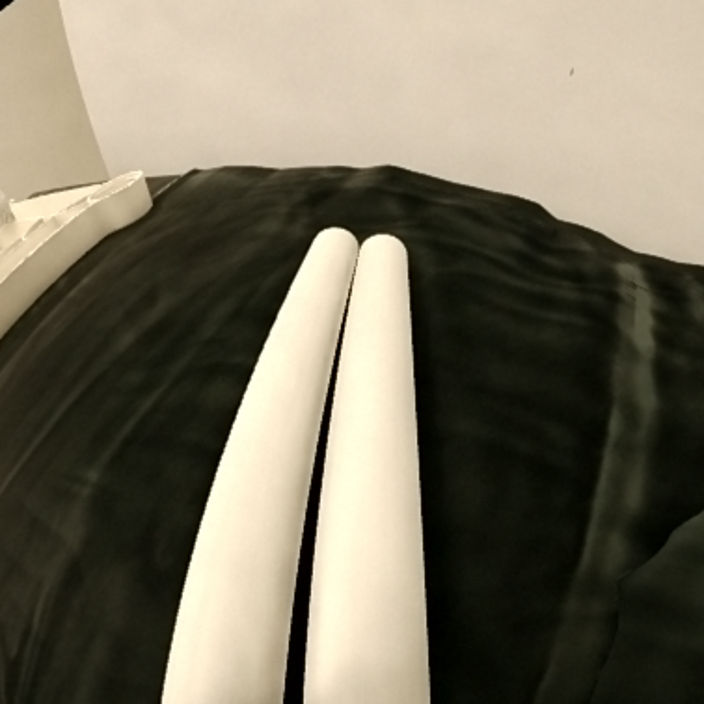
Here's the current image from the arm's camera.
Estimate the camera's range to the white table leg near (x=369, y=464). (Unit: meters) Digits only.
0.121

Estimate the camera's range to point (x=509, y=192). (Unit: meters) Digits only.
0.298

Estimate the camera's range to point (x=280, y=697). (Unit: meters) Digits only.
0.085

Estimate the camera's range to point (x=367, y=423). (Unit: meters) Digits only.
0.132

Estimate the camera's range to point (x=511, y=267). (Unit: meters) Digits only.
0.240

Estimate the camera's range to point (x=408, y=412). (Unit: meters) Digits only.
0.142

